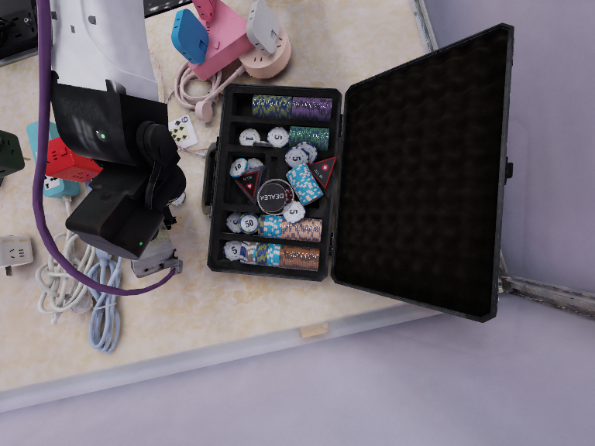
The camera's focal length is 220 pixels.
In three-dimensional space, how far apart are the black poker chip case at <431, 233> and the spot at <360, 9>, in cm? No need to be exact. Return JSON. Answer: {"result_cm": 47}
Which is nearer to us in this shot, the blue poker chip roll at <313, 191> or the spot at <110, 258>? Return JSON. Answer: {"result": "blue poker chip roll at <313, 191>"}
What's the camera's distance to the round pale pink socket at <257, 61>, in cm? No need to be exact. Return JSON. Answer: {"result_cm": 42}
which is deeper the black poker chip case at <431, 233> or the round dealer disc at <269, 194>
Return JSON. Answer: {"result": "round dealer disc"}
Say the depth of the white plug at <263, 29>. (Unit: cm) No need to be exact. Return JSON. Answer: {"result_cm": 38}
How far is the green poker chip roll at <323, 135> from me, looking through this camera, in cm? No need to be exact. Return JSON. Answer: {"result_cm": 37}
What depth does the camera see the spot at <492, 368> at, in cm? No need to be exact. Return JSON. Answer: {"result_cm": 26}
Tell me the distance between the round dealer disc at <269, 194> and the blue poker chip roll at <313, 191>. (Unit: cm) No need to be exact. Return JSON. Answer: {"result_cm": 8}
